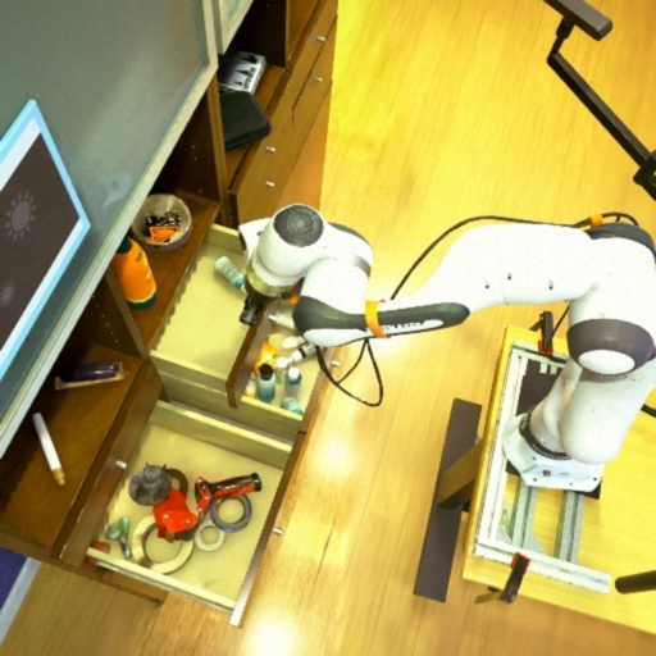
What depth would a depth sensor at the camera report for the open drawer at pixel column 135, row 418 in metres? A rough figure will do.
1.2
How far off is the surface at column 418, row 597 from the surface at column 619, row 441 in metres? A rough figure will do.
1.2
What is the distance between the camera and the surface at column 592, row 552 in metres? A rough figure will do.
1.5
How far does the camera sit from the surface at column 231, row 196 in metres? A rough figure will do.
1.4
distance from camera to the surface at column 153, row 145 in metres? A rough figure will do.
0.9
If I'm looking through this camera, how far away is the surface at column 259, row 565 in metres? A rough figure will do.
1.2
